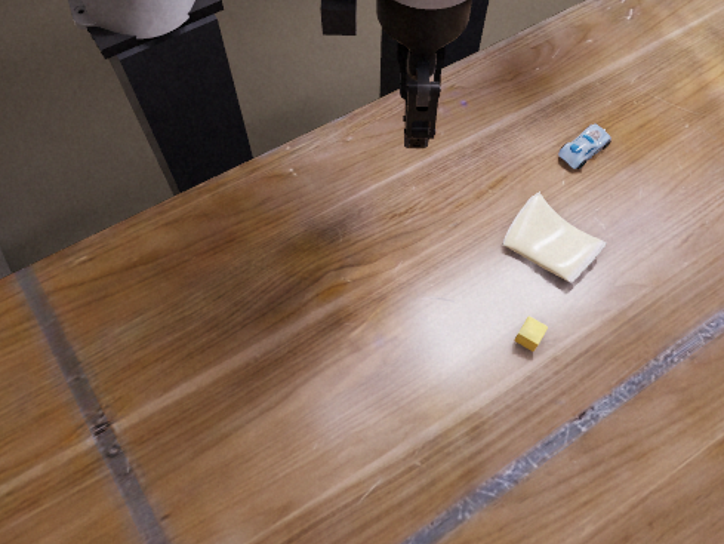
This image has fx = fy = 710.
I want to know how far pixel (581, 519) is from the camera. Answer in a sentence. The picture puts pixel (581, 519) at a depth of 70.4 cm.
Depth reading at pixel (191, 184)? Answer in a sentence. The picture puts pixel (191, 184) at a depth of 125.1 cm.
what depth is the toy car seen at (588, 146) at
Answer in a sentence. From the viewpoint of this photo, the toy car seen at (588, 146) is 86.8 cm away.
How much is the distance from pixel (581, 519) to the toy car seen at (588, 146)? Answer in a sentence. The estimated distance from the toy car seen at (588, 146) to pixel (581, 519) is 44.3 cm.
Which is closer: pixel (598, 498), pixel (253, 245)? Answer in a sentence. The nearer to the camera, of pixel (598, 498) and pixel (253, 245), is pixel (598, 498).
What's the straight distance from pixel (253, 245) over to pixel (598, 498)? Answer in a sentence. As the crow flies, pixel (253, 245) to pixel (598, 498) is 46.8 cm.
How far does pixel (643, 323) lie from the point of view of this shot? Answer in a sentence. Relative to the camera, pixel (643, 323) sits at a depth of 79.1 cm.
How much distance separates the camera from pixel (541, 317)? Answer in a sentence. The range from the camera to pixel (541, 317) is 79.5 cm.
